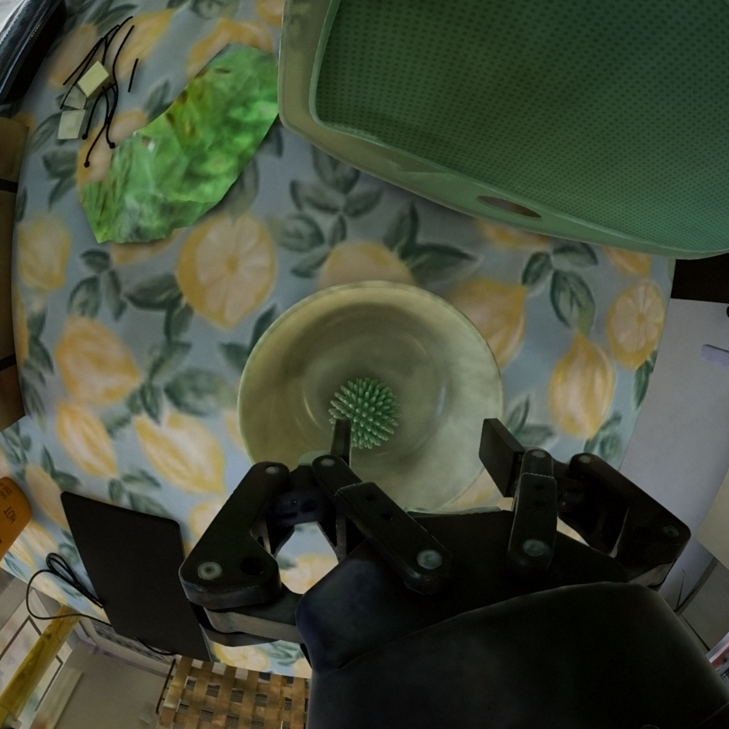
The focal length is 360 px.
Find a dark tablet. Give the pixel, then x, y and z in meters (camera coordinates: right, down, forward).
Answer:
[157,601], at (-0.231, 0.264, 0.297)

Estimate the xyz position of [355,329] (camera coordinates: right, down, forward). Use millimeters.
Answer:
(-6, -23, 233)

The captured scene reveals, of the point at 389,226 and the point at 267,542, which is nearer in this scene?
the point at 267,542

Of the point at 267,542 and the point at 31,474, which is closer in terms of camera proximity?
the point at 267,542

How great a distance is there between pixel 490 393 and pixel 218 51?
30.8 centimetres

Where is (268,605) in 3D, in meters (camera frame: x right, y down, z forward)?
(-0.022, 0.056, 0.069)

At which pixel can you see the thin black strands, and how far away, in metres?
(109, 119), 0.187 metres

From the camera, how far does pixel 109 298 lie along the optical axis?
225 mm

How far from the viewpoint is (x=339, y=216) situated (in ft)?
0.723

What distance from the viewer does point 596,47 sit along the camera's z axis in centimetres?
6.7

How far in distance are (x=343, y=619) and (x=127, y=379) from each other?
10.20 inches

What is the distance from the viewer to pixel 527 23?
0.223 feet

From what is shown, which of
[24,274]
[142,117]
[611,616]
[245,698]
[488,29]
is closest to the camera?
[611,616]

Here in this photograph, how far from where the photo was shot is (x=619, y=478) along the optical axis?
0.101 m

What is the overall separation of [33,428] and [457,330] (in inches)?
15.46

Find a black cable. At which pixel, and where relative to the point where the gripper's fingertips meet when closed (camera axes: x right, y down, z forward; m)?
(94, 601), offset (-0.373, 0.272, 0.129)

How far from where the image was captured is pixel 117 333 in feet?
0.762

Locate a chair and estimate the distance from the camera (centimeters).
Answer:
[297, 711], 50.7 centimeters

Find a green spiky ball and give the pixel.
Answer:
[363,406]

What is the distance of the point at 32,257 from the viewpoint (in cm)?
21.1

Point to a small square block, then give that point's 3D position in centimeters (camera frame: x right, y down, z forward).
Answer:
(74, 129), at (-23.9, -19.4, 18.3)

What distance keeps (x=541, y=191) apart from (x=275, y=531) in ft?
0.673

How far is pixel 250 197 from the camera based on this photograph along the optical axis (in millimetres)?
214
